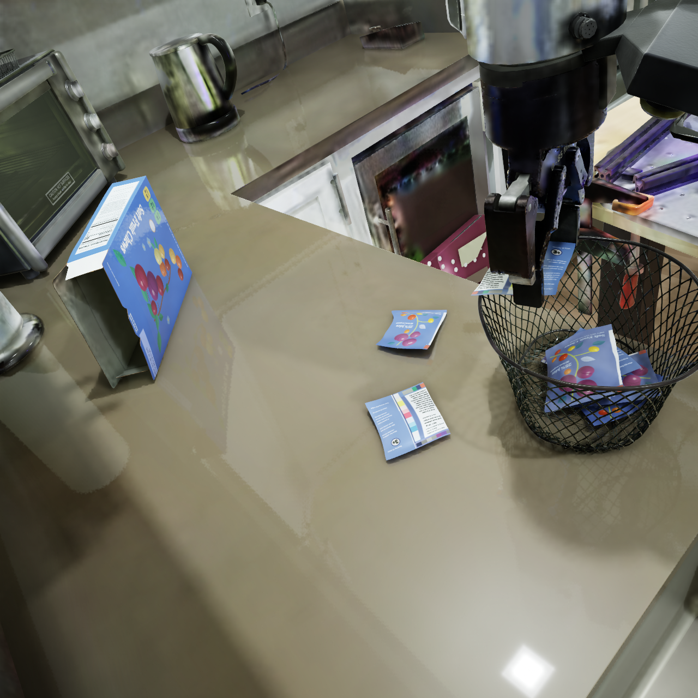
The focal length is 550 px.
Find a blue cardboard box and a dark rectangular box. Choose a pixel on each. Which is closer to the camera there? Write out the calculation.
Blue cardboard box: pixel (150, 280), depth ≈ 71.3 cm
Dark rectangular box: pixel (411, 32), depth ≈ 154.6 cm
Comparison: 71.3 < 154.6
Closer: blue cardboard box
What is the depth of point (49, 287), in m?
0.98
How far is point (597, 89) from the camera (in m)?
0.32
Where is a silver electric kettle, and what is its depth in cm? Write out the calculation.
Location: (186, 90)
Edge pixels: (162, 91), (236, 65)
Span in pixels = √((236 - 162)² + (91 - 65)²) = 78 px
True span ≈ 19.2 cm
Distance = focal length · true span / span in pixels = 550 · 19.2 / 78 = 135.4 cm
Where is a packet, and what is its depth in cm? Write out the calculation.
Location: (410, 425)
Edge pixels: (377, 431), (437, 408)
Span in pixels = √((437 - 377)² + (431 - 408)²) = 64 px
True span ≈ 6.3 cm
Distance = focal length · true span / span in pixels = 550 · 6.3 / 64 = 54.1 cm
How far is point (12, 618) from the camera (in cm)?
49.2
